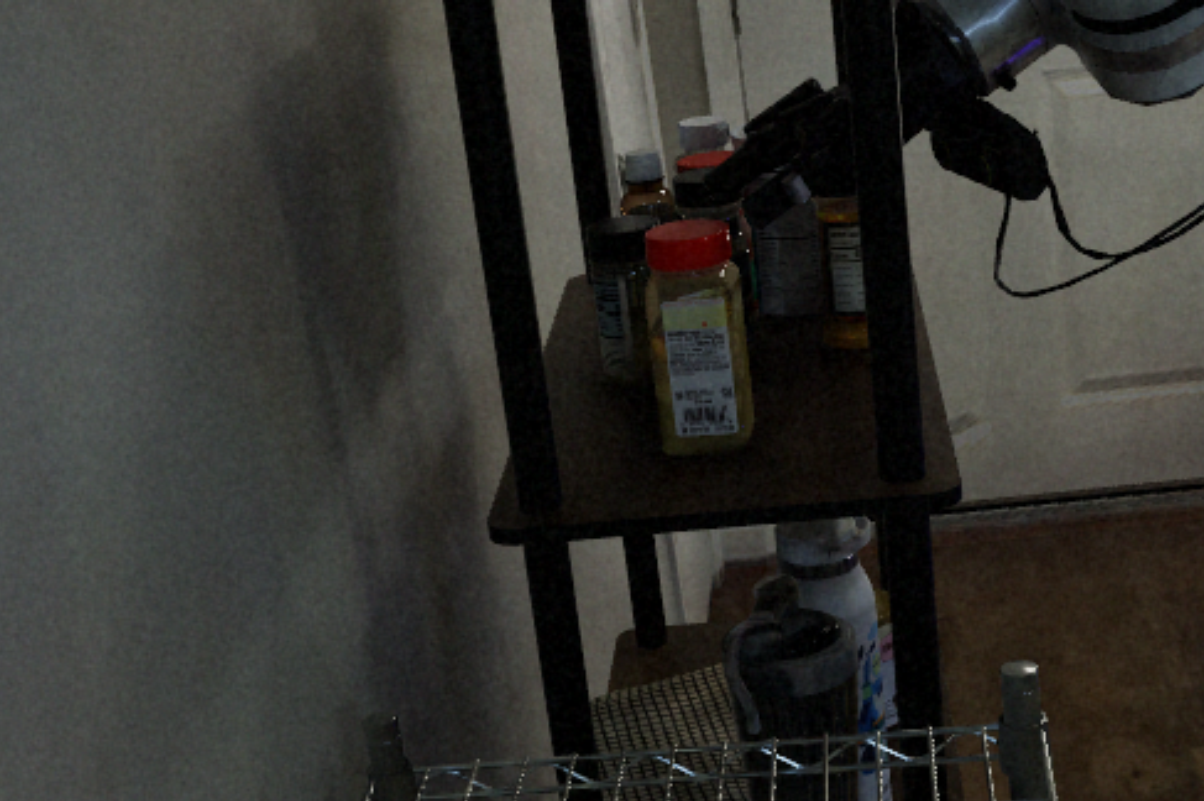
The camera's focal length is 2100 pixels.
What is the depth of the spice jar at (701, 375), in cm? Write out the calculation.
Physical span ≈ 12.4 cm
Edge pixels: (690, 269), (710, 454)
Span in pixels = sqrt((710 - 690)^2 + (454 - 269)^2) = 186 px
Depth = focal length * physical span / span in pixels = 2100 * 12.4 / 186 = 140.0 cm
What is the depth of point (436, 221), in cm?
181.0
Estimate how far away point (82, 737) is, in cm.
92.8
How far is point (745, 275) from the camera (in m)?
1.58
